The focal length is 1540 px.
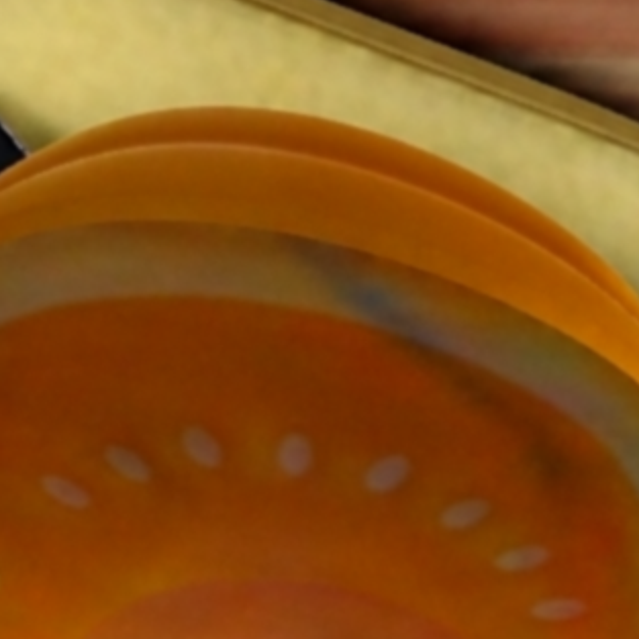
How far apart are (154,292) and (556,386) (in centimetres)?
1.7

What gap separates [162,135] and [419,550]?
22mm

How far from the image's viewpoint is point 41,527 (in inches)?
2.84

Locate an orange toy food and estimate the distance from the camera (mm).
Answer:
(145, 513), 71 mm

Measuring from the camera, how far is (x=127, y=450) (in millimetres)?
68

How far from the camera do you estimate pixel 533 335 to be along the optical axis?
6.2 centimetres

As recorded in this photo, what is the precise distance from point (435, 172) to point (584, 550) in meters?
0.02

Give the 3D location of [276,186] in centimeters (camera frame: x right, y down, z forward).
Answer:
(-0.2, -0.5, 6.1)

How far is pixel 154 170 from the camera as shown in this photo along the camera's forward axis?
6.2cm

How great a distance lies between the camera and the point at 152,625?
76 mm

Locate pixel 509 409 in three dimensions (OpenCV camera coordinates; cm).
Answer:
(0.8, 0.4, 6.4)

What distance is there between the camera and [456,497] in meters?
0.07

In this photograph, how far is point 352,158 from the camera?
0.07 m

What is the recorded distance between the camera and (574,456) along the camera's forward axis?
66mm
